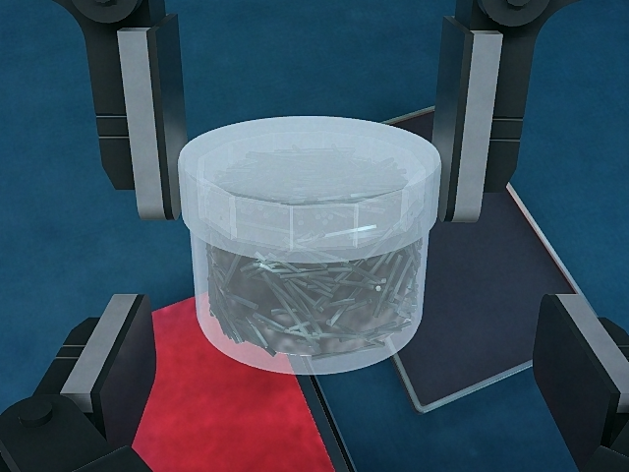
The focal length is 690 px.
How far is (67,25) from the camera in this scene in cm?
34.4

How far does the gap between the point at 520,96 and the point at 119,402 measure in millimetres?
93

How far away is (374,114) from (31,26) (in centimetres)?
17.8

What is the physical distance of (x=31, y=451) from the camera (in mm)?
101

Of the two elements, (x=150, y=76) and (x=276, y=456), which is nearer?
(x=150, y=76)

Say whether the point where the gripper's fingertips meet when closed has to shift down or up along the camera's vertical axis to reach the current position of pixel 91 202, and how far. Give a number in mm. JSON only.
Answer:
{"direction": "up", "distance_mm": 33}

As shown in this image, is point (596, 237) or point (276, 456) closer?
point (276, 456)

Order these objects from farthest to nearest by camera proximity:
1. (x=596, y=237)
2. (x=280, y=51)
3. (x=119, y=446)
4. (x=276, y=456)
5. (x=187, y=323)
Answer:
(x=280, y=51) > (x=596, y=237) > (x=187, y=323) > (x=276, y=456) > (x=119, y=446)

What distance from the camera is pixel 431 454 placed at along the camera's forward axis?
24.3 cm

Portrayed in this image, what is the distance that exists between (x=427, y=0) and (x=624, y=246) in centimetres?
16.0

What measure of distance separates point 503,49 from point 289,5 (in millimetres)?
247

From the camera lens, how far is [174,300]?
27.1 centimetres

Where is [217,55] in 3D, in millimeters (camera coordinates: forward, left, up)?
(335, 47, 88)

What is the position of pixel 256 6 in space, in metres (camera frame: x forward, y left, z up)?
(0.352, 0.030, 0.117)

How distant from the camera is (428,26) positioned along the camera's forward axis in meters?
0.346

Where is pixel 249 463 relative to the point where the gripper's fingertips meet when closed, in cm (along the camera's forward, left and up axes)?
(7.3, 2.9, -5.8)

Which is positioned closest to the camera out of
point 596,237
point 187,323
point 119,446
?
point 119,446

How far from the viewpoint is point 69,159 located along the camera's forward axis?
11.97 inches

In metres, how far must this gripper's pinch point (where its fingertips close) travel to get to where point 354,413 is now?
0.102

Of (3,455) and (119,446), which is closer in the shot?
(3,455)

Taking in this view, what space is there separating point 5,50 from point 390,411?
0.250 m

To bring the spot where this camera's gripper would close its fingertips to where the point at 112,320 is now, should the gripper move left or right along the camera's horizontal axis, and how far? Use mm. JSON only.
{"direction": "left", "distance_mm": 47}

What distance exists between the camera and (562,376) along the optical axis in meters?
0.137

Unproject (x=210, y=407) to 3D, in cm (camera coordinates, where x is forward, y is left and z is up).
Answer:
(24.0, 3.6, -6.0)

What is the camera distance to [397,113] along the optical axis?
0.318m

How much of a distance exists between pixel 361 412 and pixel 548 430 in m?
0.067

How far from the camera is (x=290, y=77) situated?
0.329 meters
